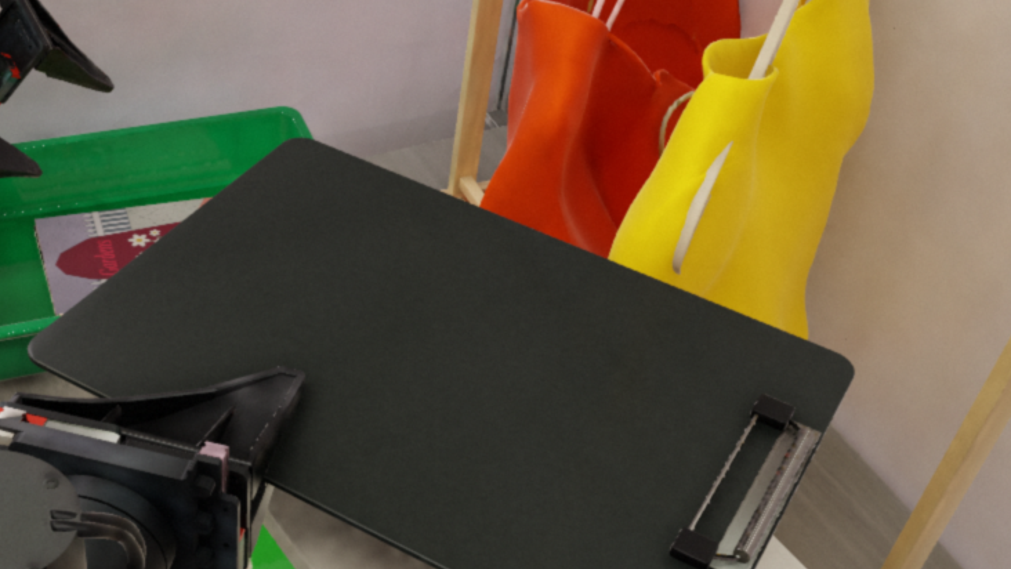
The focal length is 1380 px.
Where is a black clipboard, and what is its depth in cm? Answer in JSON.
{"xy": [630, 519], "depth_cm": 54.9}
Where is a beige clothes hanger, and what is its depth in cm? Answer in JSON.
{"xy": [767, 60], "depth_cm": 76.4}
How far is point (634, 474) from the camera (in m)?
0.568
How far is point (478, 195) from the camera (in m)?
1.311
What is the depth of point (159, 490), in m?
0.502
